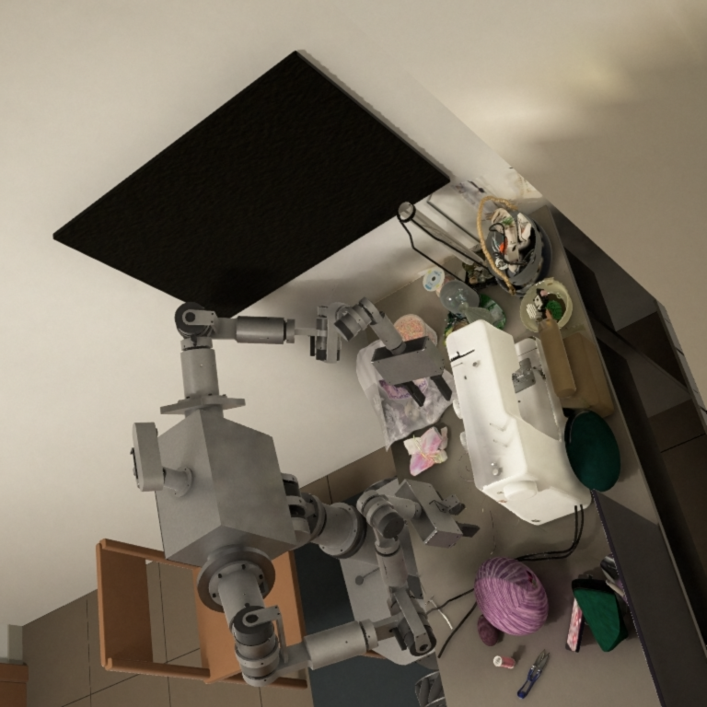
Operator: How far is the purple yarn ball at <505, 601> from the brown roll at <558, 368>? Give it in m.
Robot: Approximately 0.50 m.
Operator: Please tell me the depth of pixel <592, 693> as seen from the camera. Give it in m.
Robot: Approximately 1.99 m.
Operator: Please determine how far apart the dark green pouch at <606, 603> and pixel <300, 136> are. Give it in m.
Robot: Approximately 1.11 m.
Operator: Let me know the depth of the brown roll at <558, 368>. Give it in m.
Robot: Approximately 2.13 m.
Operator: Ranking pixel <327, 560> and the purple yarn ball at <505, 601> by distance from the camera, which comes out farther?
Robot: Pixel <327, 560>.
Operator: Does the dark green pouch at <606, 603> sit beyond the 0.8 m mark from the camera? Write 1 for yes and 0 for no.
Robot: 1
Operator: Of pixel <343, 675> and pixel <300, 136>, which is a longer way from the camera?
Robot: Pixel <343, 675>.
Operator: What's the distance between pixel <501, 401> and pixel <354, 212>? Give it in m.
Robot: Approximately 0.61 m.
